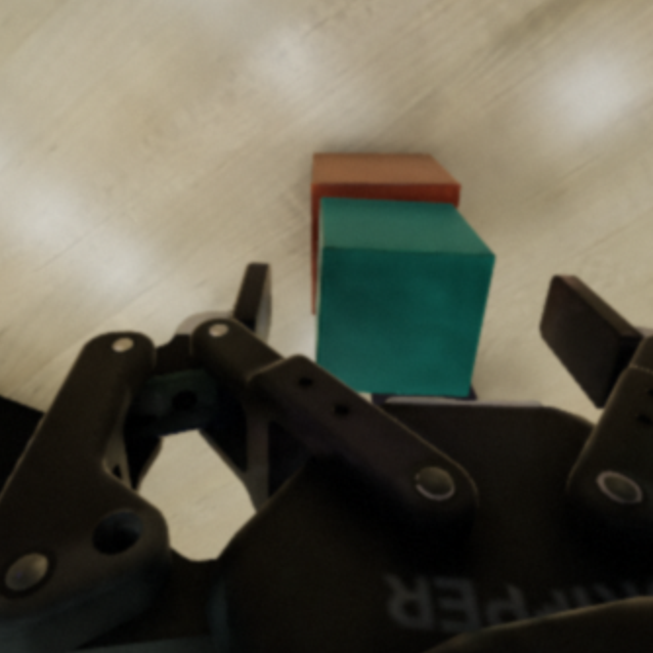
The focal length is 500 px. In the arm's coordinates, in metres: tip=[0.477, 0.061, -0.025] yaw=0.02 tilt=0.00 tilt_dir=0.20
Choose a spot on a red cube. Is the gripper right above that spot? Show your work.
Red cube: pixel (435, 184)
Where the gripper would land: (398, 264)
Error right in the image ~ 0.010 m
Error up in the image ~ 0.029 m
Image right, in the arm's axes = (cos(yaw), sin(yaw)) = (cos(0.02), sin(0.02)) = (1.000, 0.020)
Image up, in the arm's axes = (-sin(yaw), cos(yaw)) = (-0.020, 1.000)
Move = error right * image right + error up * image up = 0.010 * (1.000, 0.020) + 0.029 * (-0.020, 1.000) = (0.009, 0.029) m
New position = tip + move = (0.477, 0.061) + (0.009, 0.029) = (0.486, 0.090) m
Length of the move = sqrt(0.009**2 + 0.029**2) = 0.030 m
Lined up (within 0.02 m)? 0.030 >= 0.02, so no
